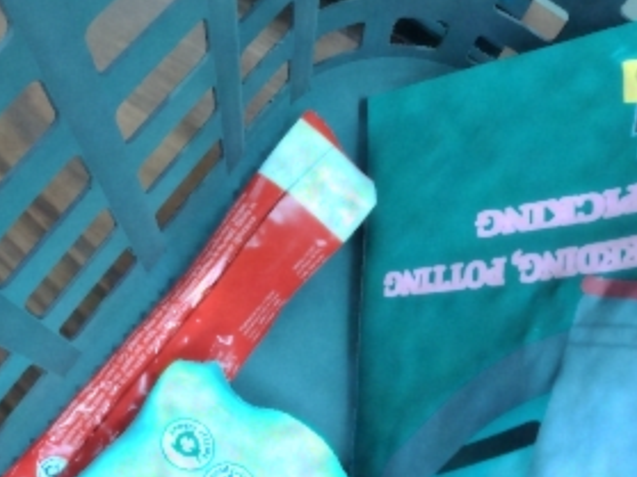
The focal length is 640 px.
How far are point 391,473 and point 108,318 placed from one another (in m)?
0.083

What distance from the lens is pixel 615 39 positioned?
144 mm

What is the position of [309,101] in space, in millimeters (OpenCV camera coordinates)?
(-2, -42, 194)

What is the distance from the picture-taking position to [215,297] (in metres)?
0.164

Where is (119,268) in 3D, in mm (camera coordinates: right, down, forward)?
(-65, 10, 203)

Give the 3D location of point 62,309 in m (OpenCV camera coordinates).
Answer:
(-0.056, 0.016, 0.132)

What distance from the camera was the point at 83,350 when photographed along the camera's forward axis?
0.157 metres

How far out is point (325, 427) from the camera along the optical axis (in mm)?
173

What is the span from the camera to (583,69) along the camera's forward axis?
0.489 feet

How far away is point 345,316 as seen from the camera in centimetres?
18.4

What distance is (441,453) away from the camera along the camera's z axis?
0.144 metres

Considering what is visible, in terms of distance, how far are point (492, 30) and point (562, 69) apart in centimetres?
3.2

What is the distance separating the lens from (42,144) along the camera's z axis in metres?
0.091

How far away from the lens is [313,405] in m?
0.175
